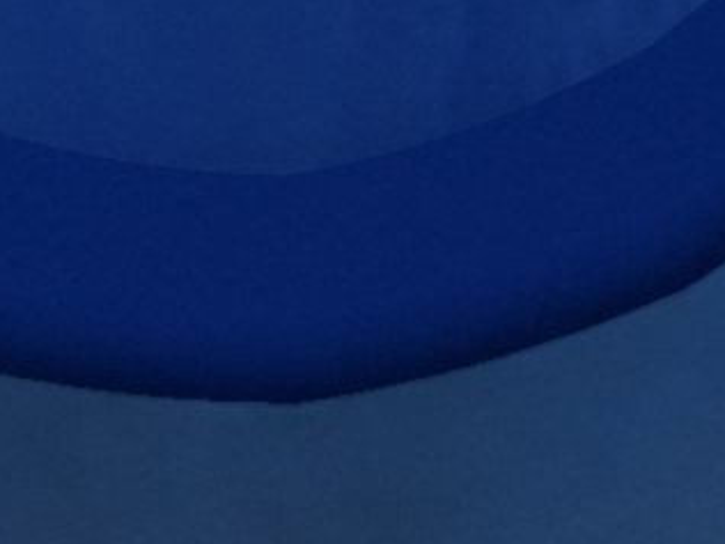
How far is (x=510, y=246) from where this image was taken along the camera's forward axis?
1.9 cm

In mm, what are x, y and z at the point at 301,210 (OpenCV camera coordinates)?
(-1, -1, 18)

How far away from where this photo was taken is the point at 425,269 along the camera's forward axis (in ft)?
0.064

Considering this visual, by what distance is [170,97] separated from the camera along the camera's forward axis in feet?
0.360

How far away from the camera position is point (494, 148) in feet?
0.060

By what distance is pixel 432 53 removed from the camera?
0.355 feet

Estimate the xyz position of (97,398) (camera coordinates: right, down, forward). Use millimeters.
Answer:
(-3, 2, 18)

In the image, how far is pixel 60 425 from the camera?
0.059ft

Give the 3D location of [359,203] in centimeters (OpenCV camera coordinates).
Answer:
(0.0, -0.1, 1.8)

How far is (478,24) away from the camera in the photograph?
0.347 ft

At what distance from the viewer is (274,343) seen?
0.066 feet

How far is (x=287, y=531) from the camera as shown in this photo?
0.065ft
